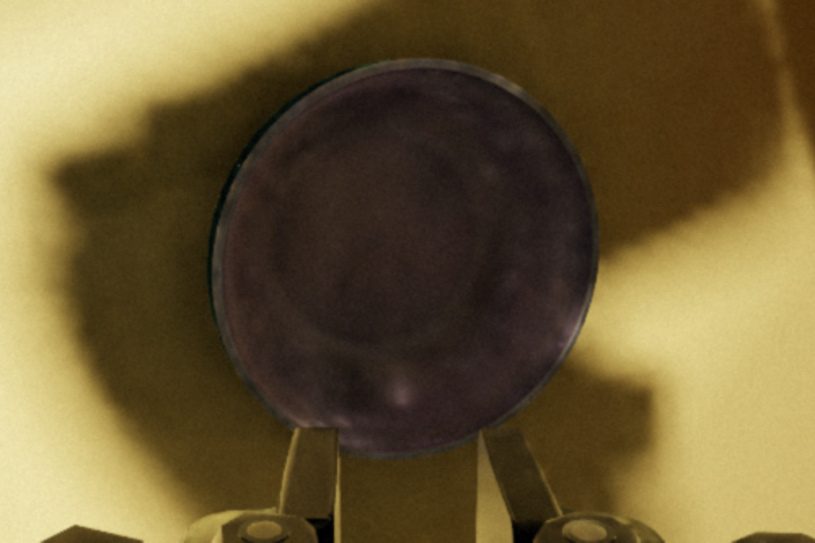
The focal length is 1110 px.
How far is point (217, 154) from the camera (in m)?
0.351
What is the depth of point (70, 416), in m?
0.351
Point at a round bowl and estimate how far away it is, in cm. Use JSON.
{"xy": [336, 240], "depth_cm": 35.0}
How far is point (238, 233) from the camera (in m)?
0.331
